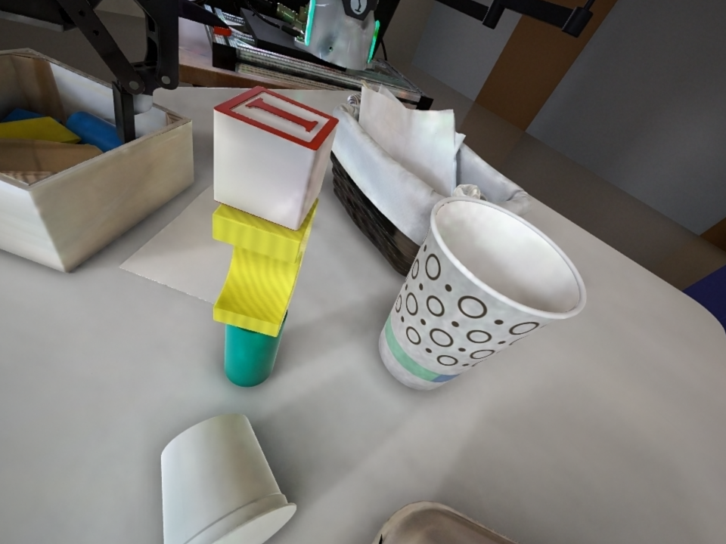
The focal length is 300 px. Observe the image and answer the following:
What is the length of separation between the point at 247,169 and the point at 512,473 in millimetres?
234

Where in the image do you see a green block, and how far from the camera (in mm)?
(244,352), 152 mm

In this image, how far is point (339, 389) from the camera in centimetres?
19.9

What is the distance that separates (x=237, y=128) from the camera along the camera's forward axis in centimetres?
8.3

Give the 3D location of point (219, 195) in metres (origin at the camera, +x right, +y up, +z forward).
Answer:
(-0.047, 0.025, 0.099)

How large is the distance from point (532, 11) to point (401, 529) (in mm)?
925

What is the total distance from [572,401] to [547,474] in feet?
0.254

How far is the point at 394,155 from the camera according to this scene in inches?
13.38

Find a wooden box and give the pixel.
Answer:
(137, 173)

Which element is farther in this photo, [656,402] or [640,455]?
[656,402]

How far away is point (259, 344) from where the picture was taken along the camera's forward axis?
0.148 m

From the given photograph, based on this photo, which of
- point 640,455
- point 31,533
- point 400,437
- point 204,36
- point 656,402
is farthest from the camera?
point 204,36

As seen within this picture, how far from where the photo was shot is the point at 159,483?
5.57 inches

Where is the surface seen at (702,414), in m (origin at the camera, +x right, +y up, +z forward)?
(0.332, -0.139, 0.301)

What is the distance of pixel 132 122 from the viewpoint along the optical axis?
208 mm

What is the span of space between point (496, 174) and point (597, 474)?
268mm

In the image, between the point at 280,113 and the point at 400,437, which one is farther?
the point at 400,437

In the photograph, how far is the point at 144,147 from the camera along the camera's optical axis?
0.692ft

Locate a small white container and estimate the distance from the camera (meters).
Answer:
(232,507), 0.110 meters

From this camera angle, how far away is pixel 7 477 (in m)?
0.128

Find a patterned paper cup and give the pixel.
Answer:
(504,282)

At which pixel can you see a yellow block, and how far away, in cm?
(273, 273), 13.8 cm
